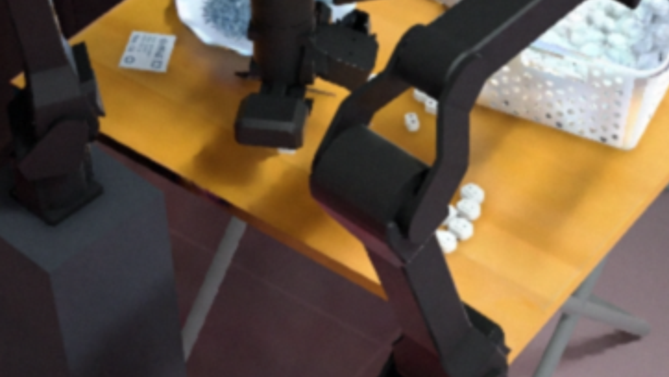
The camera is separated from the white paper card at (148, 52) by 5 ft.
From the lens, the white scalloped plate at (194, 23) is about 5 ft away.
